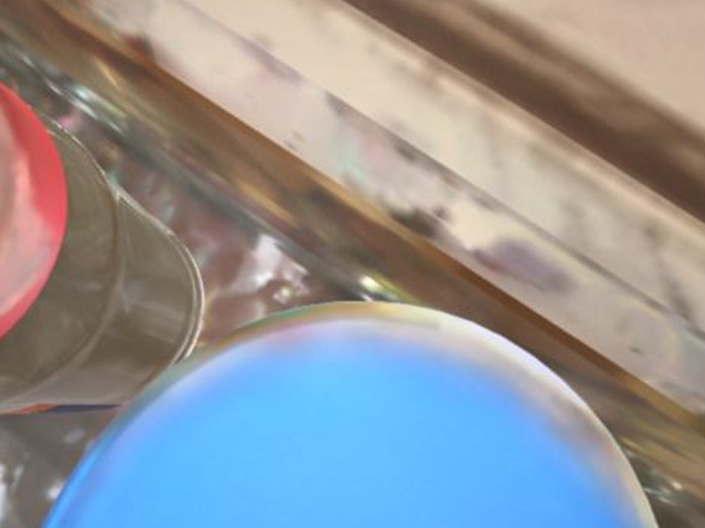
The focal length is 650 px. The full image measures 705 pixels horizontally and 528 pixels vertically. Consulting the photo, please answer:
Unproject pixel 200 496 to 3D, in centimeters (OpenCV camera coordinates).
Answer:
(-1.5, 2.4, 6.6)

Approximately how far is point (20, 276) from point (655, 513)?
22.4cm

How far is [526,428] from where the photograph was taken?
0.067 meters

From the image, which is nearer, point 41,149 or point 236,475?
point 236,475

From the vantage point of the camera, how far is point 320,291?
0.829ft

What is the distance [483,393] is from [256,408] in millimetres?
24

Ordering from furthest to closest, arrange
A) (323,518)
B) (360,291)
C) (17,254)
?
(360,291), (17,254), (323,518)

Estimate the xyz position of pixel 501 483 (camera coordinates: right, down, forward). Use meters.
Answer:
(0.015, 0.023, 0.066)

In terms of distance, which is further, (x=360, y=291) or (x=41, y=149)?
(x=360, y=291)

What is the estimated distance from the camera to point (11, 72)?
0.888ft

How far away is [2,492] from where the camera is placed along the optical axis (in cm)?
24.7

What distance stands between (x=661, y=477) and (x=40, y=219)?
0.197 meters

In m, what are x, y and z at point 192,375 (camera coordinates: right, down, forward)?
(-0.017, 0.012, 0.068)

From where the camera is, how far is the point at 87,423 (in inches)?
9.85

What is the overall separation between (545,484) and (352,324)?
26mm

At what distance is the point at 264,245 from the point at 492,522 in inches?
7.83

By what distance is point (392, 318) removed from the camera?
69 millimetres

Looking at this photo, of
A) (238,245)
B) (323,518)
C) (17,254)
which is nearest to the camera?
(323,518)

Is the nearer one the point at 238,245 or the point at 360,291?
the point at 360,291

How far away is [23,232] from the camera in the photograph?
11.7 centimetres

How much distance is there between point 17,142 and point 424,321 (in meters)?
0.087

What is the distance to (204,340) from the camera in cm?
25.0

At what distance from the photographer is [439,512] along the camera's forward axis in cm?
6.5
